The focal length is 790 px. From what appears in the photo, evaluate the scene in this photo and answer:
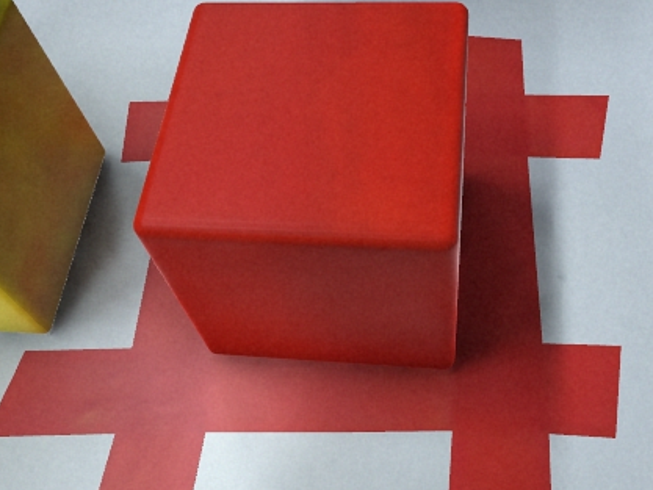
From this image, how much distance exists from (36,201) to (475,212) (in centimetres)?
9.2

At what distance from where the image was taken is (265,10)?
0.459 feet

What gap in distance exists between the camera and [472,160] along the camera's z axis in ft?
0.586

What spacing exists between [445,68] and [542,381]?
0.209 ft

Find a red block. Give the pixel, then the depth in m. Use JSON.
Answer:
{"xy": [312, 208], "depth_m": 0.117}

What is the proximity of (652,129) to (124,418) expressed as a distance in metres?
0.131

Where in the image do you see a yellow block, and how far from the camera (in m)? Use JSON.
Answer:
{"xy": [3, 182], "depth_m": 0.150}

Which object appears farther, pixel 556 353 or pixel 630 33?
pixel 630 33

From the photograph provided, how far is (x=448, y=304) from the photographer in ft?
0.422

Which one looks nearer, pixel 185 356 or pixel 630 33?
pixel 185 356

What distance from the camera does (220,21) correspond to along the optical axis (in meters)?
0.140

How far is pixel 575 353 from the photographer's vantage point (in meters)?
0.153

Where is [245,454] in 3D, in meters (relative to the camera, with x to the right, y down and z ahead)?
(-0.016, 0.040, 0.152)

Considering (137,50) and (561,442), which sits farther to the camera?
(137,50)

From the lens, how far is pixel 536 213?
0.557 feet

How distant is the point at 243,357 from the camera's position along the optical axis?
16.1 centimetres

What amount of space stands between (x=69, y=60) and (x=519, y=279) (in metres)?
0.131

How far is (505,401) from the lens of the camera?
5.90 inches

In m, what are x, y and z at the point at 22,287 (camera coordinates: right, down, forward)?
(-0.060, 0.008, 0.158)
